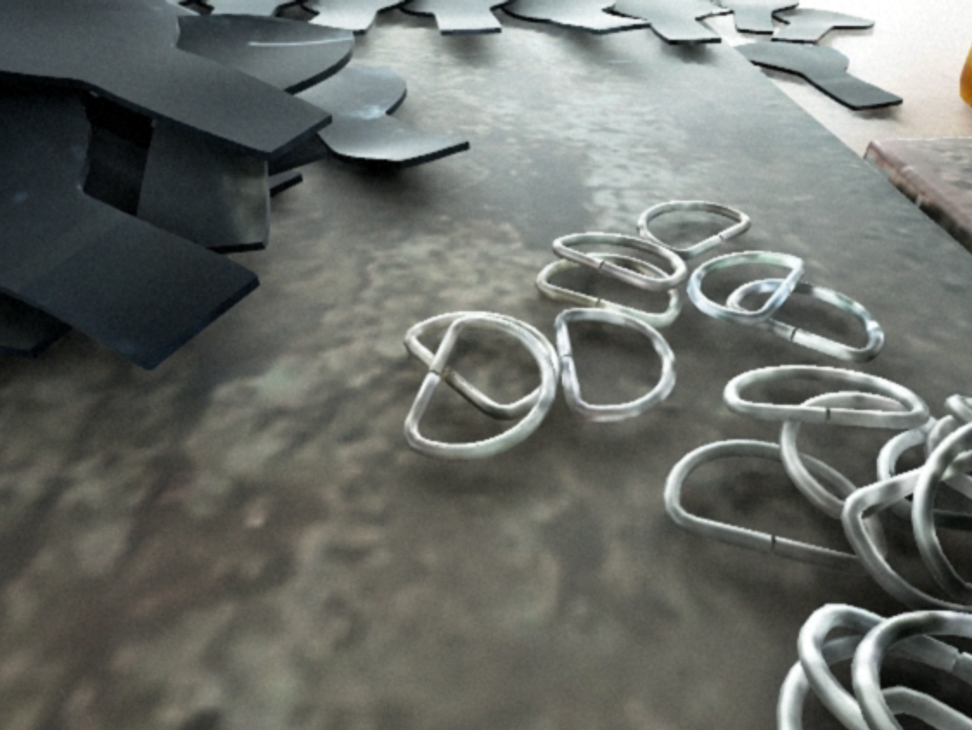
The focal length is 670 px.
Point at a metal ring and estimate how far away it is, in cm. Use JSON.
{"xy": [642, 220], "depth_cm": 13.0}
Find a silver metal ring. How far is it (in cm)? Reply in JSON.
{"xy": [625, 275], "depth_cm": 10.9}
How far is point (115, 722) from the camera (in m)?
0.058
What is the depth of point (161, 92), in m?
0.120
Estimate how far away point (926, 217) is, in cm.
14.5
